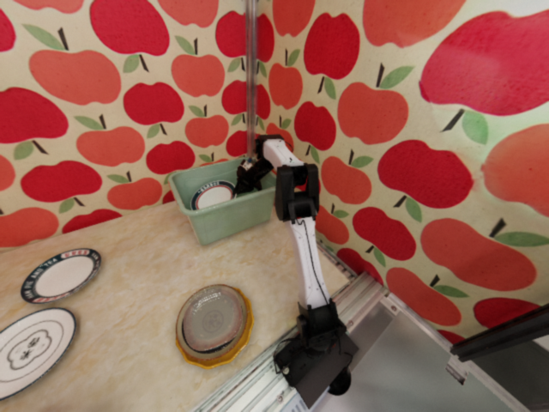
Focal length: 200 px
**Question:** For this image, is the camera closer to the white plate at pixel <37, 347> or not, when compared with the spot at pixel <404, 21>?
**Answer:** no

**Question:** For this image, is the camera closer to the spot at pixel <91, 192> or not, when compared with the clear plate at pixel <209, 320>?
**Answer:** no

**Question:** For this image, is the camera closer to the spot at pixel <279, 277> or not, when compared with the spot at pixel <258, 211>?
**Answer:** yes

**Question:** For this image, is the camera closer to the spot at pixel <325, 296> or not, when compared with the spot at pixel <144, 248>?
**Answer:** yes

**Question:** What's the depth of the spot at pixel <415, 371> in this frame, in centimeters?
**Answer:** About 48.4cm from the camera.

